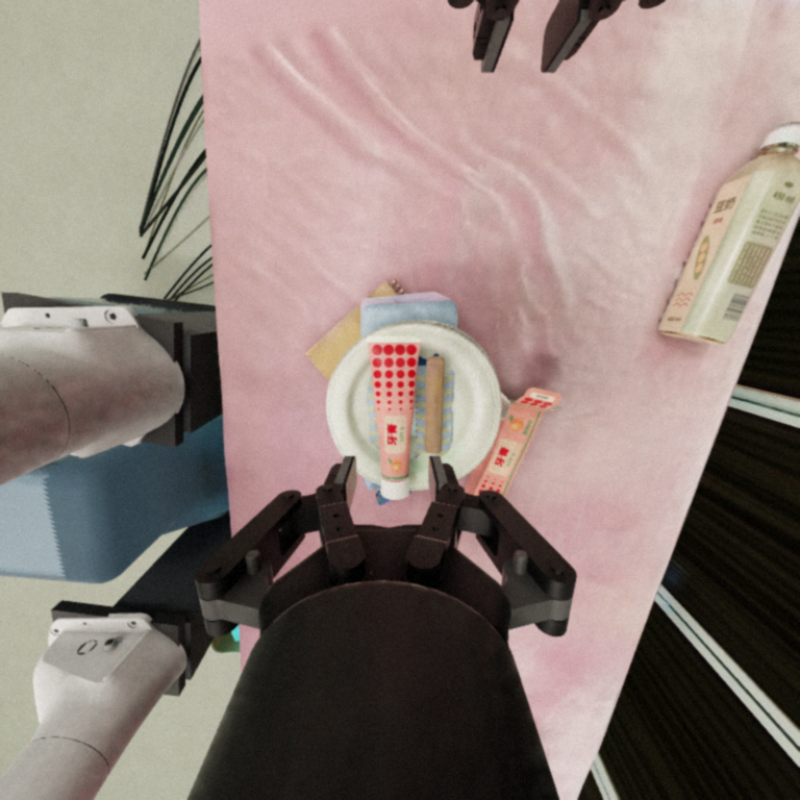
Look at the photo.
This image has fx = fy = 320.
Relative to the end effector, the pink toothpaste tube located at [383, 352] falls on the left.
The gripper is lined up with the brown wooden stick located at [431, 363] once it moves 4 cm right and 5 cm up.
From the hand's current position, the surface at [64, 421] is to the left.
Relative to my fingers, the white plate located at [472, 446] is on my right.
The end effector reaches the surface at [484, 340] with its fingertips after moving 12 cm right, 6 cm up and 24 cm forward.
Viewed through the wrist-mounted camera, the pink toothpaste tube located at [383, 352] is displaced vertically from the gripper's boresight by 6 cm up.
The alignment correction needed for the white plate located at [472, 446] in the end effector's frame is 8 cm right and 4 cm down.
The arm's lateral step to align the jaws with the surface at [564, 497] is 26 cm right.
